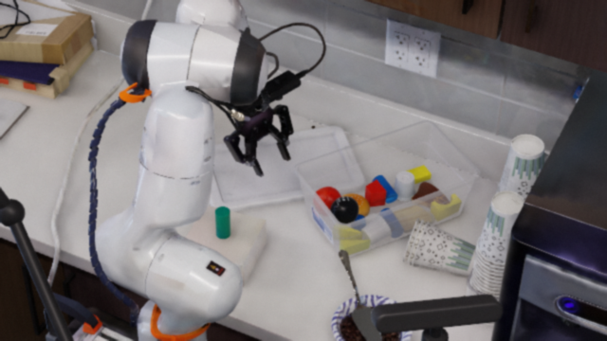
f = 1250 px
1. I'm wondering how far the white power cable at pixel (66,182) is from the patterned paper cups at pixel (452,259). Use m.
0.81 m
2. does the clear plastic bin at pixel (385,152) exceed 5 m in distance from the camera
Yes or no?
no
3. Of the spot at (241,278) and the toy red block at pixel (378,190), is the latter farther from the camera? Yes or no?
yes
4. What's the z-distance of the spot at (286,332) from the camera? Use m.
2.34 m
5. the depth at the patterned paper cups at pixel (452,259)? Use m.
2.42 m
